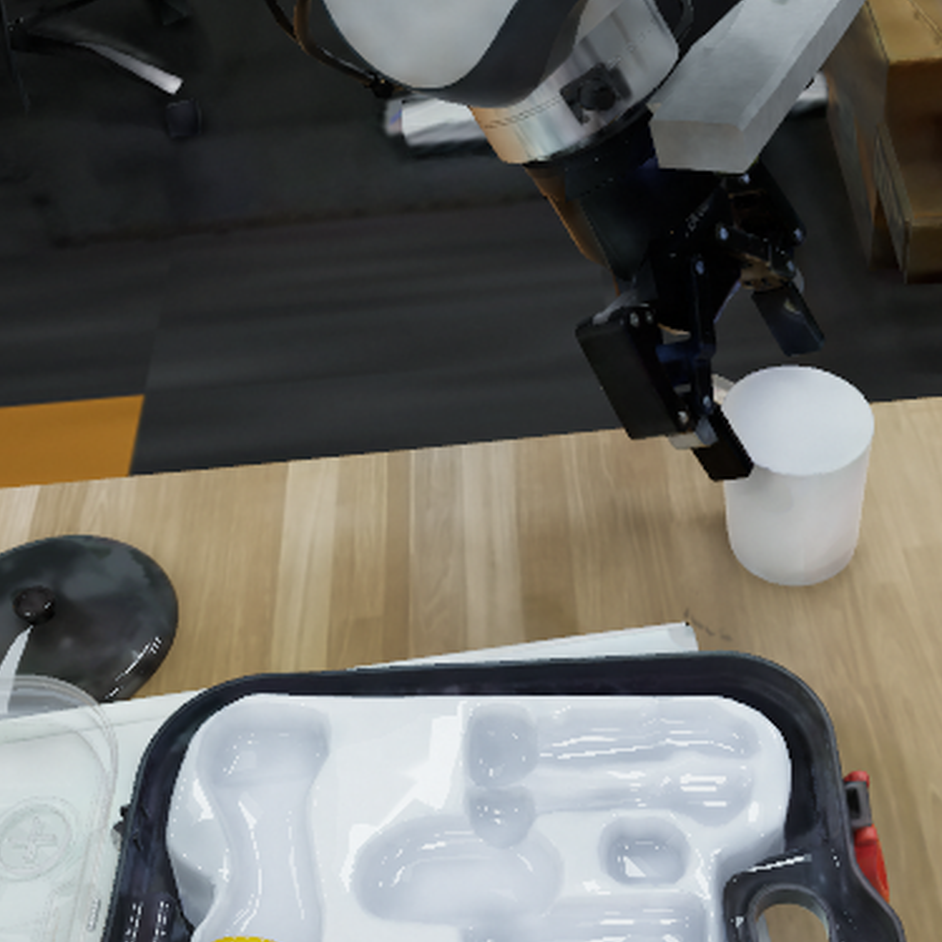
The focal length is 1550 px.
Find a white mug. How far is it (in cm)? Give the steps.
Pixel: (792, 418)
Edges: (789, 366), (811, 584)
Span in the image = √((811 − 789)² + (584 − 366)²) = 219 px
Physical span ≈ 10.6 cm
Depth = focal length × physical span ÷ span in the image = 1550 × 10.6 ÷ 219 = 75.0 cm
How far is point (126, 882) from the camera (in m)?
0.490
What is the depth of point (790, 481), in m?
0.699
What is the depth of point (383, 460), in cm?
83.6
